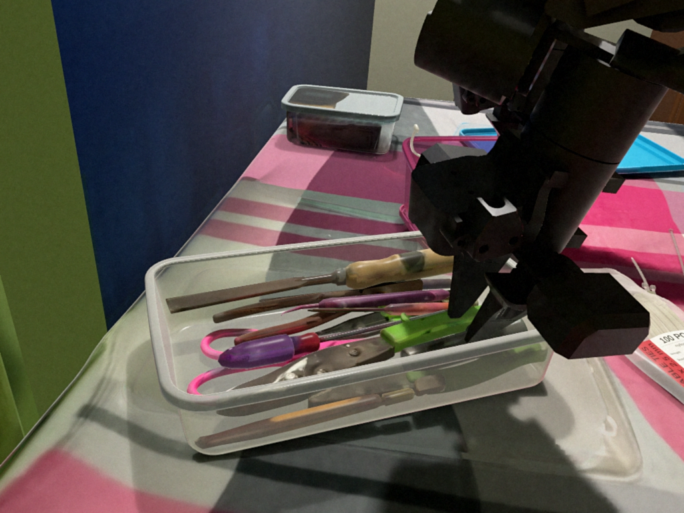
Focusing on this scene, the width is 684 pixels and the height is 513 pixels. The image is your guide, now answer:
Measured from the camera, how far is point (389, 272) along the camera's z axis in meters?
0.479

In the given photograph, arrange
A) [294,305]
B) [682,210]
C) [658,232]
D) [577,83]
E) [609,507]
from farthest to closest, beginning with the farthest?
1. [682,210]
2. [658,232]
3. [294,305]
4. [609,507]
5. [577,83]

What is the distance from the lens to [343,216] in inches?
25.32

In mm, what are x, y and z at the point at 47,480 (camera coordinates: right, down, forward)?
(-169, 128, 336)

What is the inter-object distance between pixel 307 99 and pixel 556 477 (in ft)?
1.969

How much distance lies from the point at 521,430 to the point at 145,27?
1.413ft

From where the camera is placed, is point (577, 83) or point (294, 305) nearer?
point (577, 83)

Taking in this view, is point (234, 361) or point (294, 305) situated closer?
point (234, 361)

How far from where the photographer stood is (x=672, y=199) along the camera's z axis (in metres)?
0.750

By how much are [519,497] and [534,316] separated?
0.113m

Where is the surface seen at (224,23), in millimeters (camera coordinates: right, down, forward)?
(-135, -270, 679)

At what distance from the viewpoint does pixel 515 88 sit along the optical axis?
0.316 m

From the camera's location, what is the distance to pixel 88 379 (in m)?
0.406

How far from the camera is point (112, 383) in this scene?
1.327 feet

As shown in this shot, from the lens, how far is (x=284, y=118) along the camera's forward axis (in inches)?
41.38

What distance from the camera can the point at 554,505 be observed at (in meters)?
0.346

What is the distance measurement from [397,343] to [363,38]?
1.913m
